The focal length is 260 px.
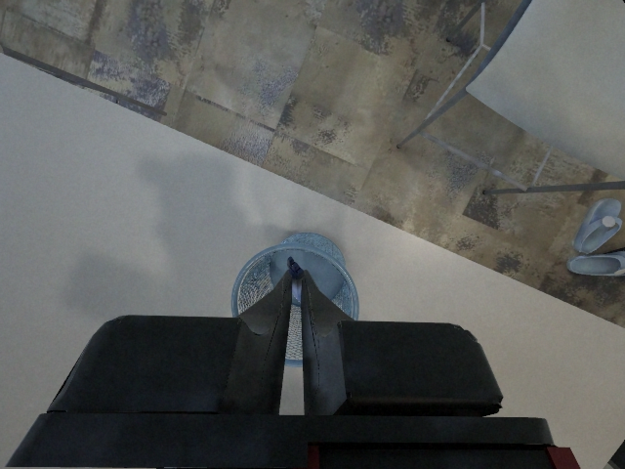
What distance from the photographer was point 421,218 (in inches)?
50.26

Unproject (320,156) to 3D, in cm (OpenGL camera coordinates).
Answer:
(4.1, 38.3, -127.6)

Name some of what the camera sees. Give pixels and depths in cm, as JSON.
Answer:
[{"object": "white chair", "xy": [553, 86], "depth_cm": 51.4}]

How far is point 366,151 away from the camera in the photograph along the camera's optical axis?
4.120ft

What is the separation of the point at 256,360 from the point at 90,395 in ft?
0.084

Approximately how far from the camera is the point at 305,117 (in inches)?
49.52

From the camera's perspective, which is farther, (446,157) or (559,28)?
(446,157)

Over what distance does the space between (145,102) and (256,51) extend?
61.5 cm

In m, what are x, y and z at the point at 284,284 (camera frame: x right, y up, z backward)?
(-0.013, -0.023, -0.117)

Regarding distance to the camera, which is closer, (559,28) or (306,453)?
(306,453)

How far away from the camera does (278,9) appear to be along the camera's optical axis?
120.3 cm

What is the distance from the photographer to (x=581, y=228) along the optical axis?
47.62 inches

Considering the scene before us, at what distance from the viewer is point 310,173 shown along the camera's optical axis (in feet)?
4.237

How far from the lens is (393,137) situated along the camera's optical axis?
1.237 metres

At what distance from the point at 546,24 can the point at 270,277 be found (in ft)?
2.311

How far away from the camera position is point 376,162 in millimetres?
1259

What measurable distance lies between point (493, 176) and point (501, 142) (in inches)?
6.17

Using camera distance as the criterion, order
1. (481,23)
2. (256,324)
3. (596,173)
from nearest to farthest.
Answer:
1. (256,324)
2. (481,23)
3. (596,173)
